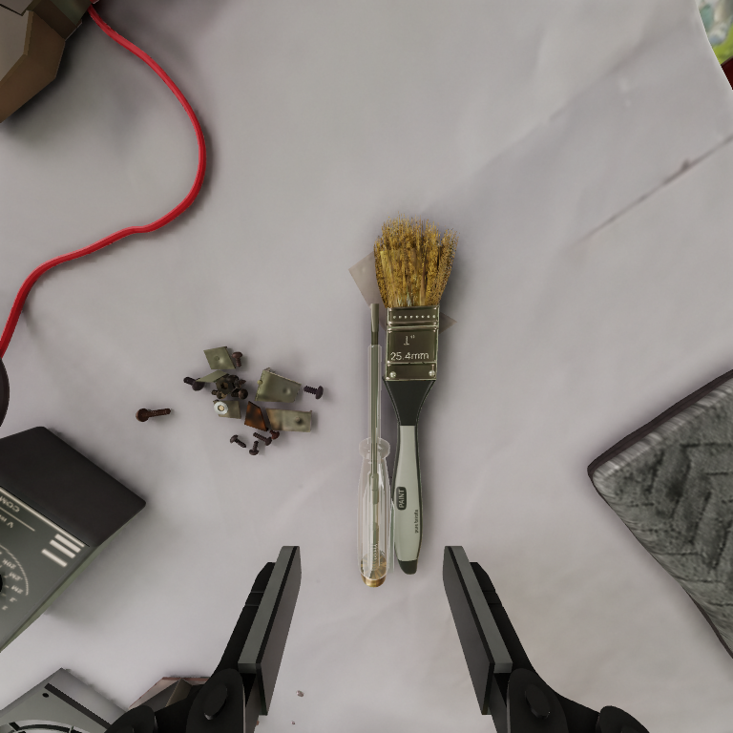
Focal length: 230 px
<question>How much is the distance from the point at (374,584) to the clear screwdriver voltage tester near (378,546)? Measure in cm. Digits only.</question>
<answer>2.7</answer>
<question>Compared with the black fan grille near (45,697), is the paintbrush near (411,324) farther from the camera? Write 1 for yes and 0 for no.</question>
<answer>0</answer>
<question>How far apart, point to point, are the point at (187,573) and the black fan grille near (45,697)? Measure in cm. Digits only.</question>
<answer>14.8</answer>
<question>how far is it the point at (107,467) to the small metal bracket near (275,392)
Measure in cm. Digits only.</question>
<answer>11.9</answer>
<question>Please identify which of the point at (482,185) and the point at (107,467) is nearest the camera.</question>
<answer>point at (482,185)</answer>
